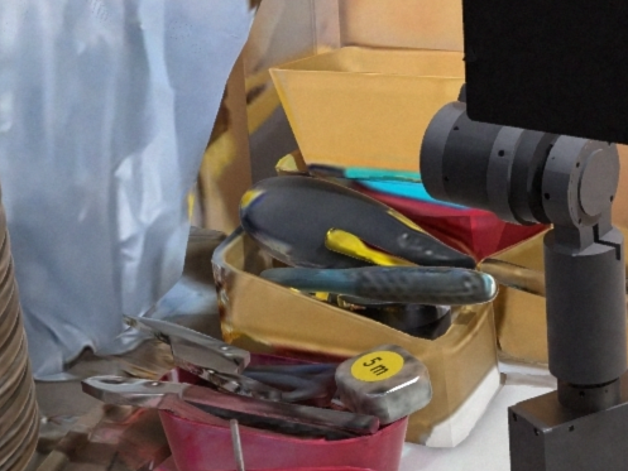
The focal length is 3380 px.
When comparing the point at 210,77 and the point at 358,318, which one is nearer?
the point at 358,318

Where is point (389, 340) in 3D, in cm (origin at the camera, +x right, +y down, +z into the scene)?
(5.5, 7.6, 244.1)

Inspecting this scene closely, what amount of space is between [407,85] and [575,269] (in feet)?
2.078

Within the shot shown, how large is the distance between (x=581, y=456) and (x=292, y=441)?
1.371 feet

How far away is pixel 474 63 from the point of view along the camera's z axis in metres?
1.577

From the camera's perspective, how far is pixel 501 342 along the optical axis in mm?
2603

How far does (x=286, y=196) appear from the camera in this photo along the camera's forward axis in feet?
8.251

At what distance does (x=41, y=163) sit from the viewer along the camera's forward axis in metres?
2.589

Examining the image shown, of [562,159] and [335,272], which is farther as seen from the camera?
[335,272]

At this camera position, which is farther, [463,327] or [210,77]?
[210,77]

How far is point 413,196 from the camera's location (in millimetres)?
2579

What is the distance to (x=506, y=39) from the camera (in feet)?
5.128

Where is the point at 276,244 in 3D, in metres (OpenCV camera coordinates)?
(-0.028, 0.007, 2.514)

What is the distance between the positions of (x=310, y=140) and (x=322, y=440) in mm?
311

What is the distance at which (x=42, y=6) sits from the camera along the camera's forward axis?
254.8cm

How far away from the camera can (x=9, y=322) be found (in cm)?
241.0

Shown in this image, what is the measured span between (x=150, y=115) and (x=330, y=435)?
350 millimetres
